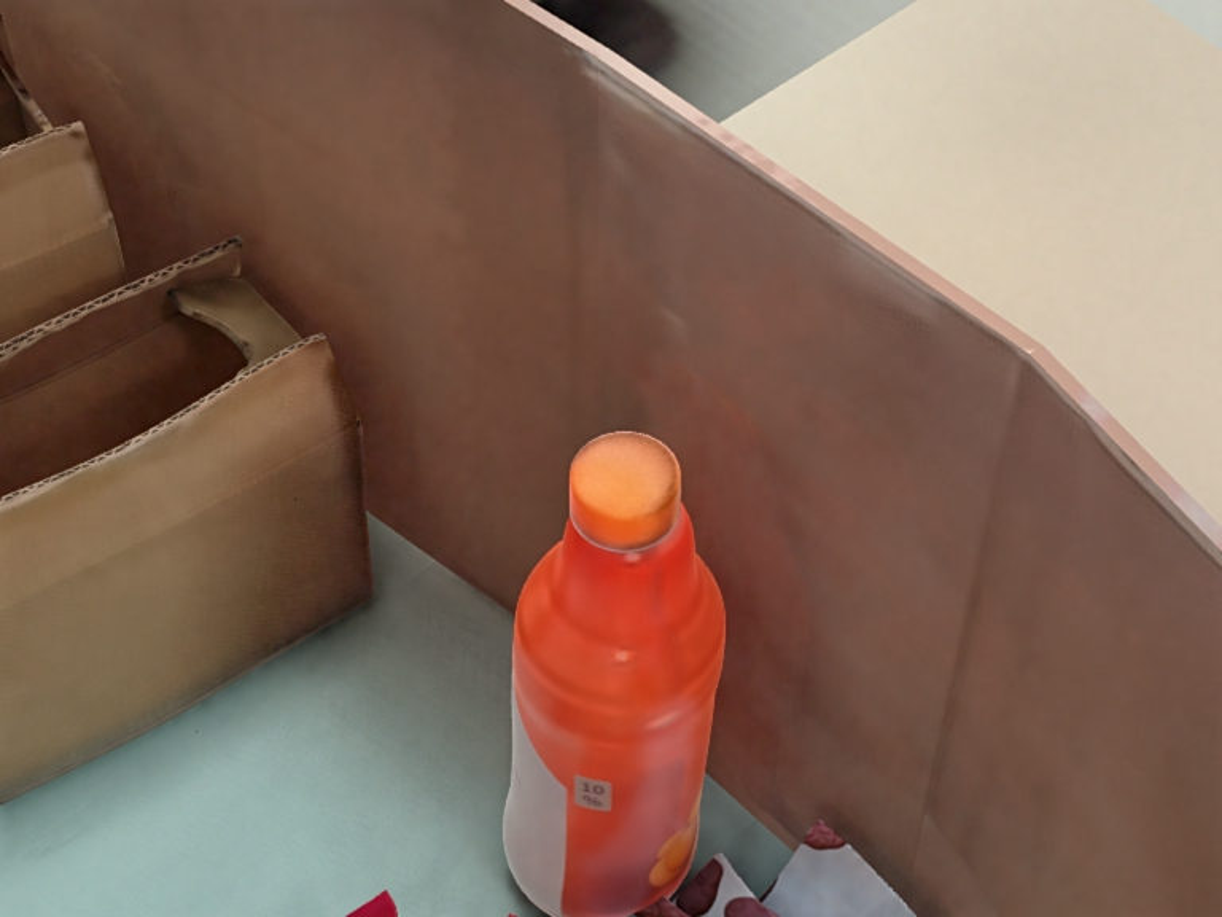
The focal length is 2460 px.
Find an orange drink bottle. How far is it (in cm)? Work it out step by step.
Pixel: (595, 720)
Edges: (512, 702), (712, 713)
Apparent size = sqrt((712 - 512)^2 + (713 - 702)^2) = 200 px
Actual size: about 8.5 cm
Distance = focal length * actual size / apparent size = 2460 * 8.5 / 200 = 104.5 cm
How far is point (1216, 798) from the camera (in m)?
0.831
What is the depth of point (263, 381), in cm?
110.3
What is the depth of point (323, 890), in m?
1.158
